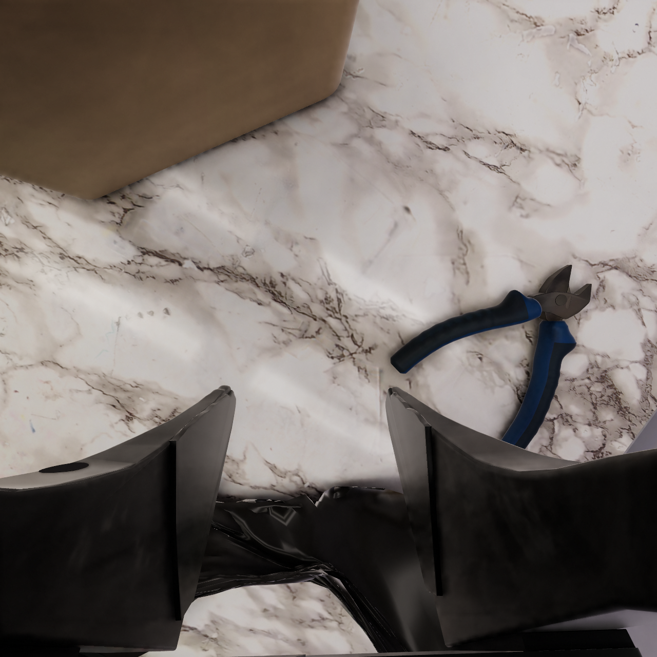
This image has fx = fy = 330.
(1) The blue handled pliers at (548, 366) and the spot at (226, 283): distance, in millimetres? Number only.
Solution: 241
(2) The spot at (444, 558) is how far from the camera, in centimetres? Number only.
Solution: 9.1
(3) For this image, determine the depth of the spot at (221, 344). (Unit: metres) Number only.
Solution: 0.243
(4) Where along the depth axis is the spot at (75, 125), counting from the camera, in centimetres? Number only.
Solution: 14.8
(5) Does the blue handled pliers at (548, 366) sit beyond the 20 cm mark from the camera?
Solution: Yes.
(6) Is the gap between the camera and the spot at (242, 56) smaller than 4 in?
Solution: No.
